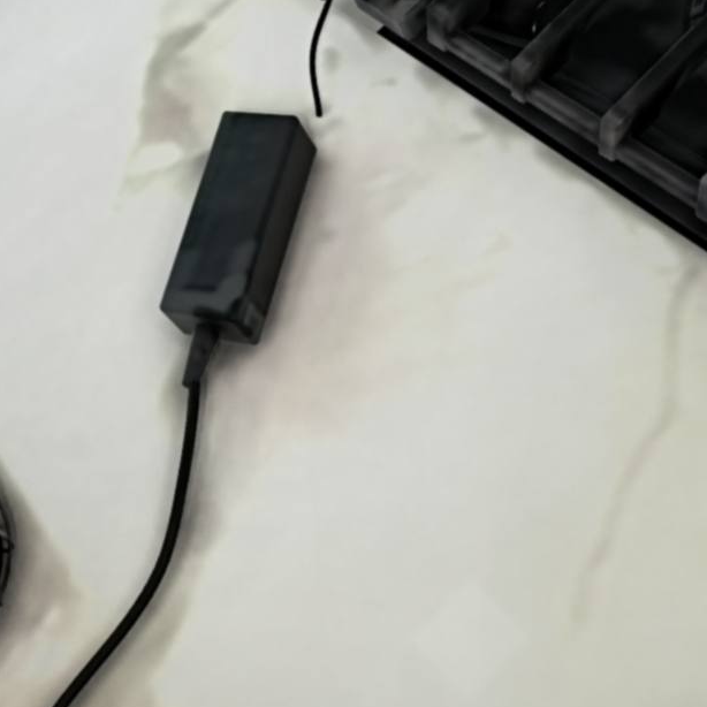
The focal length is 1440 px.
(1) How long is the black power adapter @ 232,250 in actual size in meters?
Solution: Around 0.148 m.
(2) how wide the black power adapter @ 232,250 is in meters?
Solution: Around 0.053 m.
